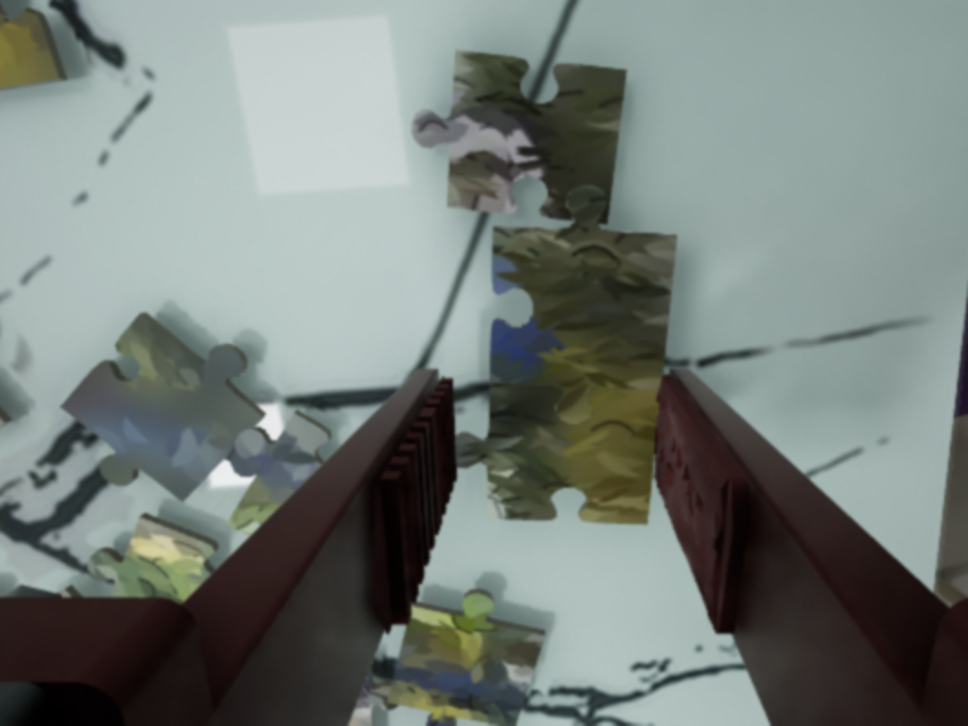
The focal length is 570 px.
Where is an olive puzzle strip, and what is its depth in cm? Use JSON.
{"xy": [606, 355], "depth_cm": 10.2}
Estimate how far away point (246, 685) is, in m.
0.04
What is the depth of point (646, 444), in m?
0.11
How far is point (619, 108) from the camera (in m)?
0.11
